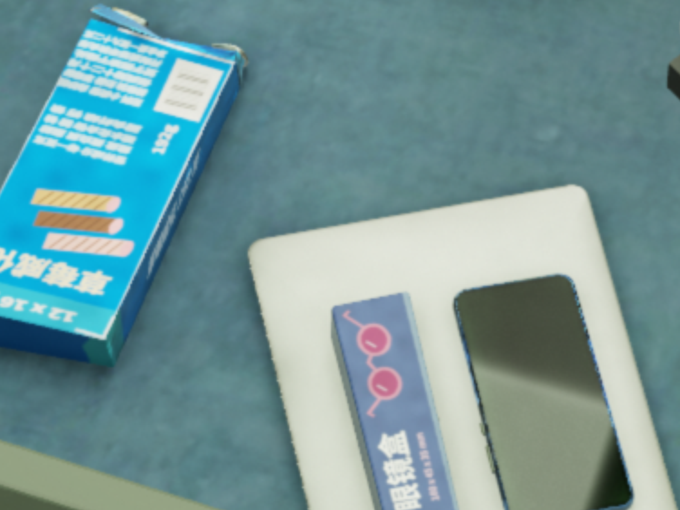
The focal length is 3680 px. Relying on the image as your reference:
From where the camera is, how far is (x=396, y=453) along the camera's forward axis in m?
2.12

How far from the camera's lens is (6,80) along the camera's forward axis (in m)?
2.31

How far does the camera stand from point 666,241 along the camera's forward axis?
224.8 centimetres

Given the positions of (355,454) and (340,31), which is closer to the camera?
(355,454)

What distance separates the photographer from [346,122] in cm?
229.5

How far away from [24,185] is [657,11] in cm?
42.2

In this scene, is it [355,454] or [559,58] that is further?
[559,58]

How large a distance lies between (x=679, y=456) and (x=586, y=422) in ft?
0.20

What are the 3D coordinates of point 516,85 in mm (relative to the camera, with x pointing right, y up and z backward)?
(110, 106, -2307)

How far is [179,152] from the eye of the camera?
2.23 meters

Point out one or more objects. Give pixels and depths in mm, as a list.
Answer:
- dark blue long box (418, 494): 2105 mm
- black smartphone (547, 406): 2166 mm
- blue cookie box (89, 250): 2199 mm

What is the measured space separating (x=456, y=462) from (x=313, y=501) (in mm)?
87

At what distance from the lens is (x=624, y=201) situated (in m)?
2.26

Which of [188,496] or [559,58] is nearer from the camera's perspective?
[188,496]

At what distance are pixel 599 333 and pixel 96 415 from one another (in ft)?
1.00

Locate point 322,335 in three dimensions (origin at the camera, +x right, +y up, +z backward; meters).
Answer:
(-0.010, -0.048, -2.200)

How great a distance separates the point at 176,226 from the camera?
225.4 centimetres

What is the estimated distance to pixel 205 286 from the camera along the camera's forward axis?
2236 mm
